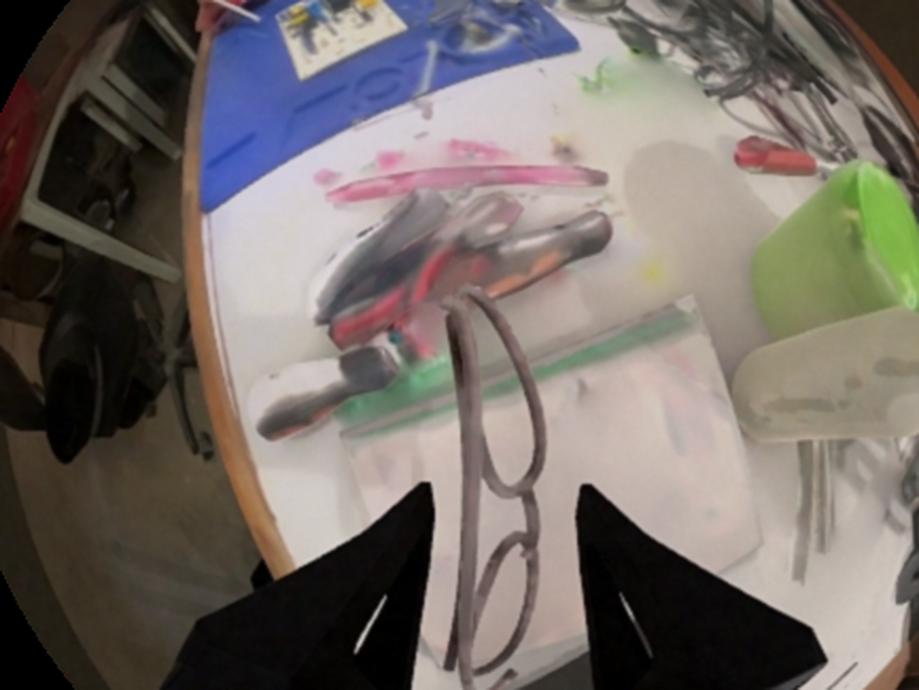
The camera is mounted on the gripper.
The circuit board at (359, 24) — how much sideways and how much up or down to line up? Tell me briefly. 12.4 centimeters left and 24.9 centimeters up.
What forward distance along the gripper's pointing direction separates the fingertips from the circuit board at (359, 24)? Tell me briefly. Looks like 22.4 centimeters.
